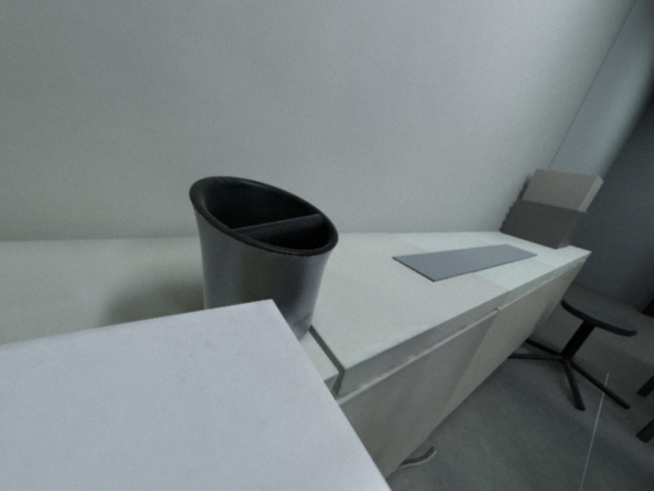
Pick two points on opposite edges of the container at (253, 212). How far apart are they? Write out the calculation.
Real size ≈ 16.5 cm
Edges: (189, 191), (337, 241)
Size in the image = √((337 - 189)² + (241 - 191)²) = 156 px
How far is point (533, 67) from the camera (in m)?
1.043
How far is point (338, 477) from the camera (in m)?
0.072
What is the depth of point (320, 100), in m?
0.563
